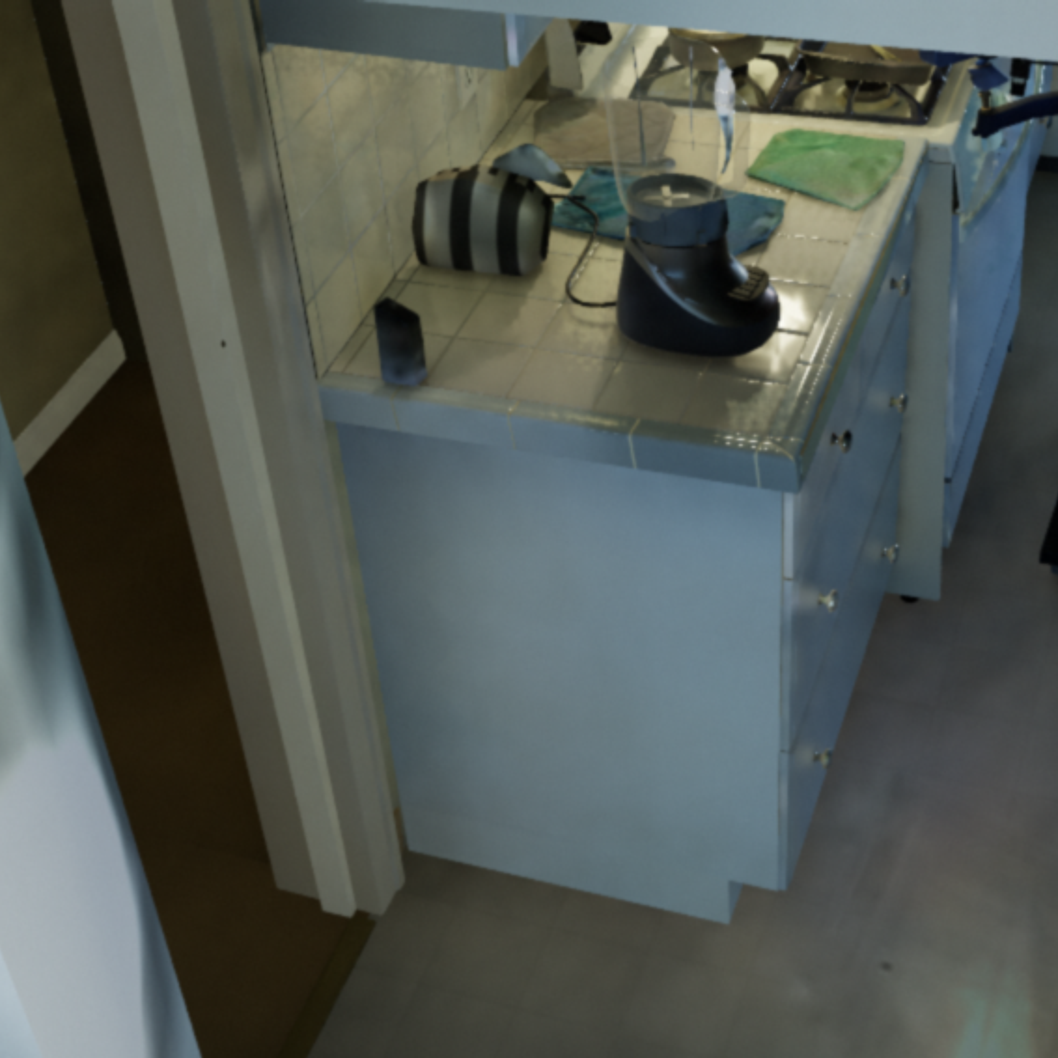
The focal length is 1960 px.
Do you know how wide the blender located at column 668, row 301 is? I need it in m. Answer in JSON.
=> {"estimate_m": 0.14}
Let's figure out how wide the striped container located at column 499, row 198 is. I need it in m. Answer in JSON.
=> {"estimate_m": 0.18}
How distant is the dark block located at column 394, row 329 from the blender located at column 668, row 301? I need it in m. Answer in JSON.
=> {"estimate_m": 0.34}
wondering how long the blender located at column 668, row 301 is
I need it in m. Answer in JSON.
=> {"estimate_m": 0.20}
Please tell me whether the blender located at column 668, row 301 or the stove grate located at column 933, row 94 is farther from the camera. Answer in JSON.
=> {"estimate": "stove grate"}
